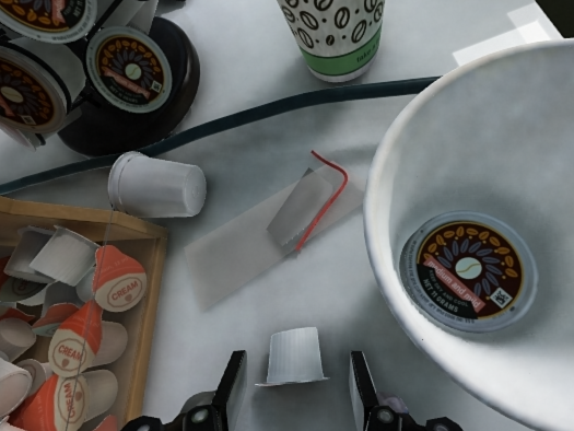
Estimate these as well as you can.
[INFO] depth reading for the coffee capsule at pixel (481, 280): 11 cm
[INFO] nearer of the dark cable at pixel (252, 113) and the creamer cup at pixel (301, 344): the creamer cup
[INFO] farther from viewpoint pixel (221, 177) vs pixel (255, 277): pixel (221, 177)
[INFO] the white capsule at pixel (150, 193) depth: 19 cm
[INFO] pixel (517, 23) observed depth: 19 cm
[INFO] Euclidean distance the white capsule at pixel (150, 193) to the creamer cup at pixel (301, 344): 13 cm
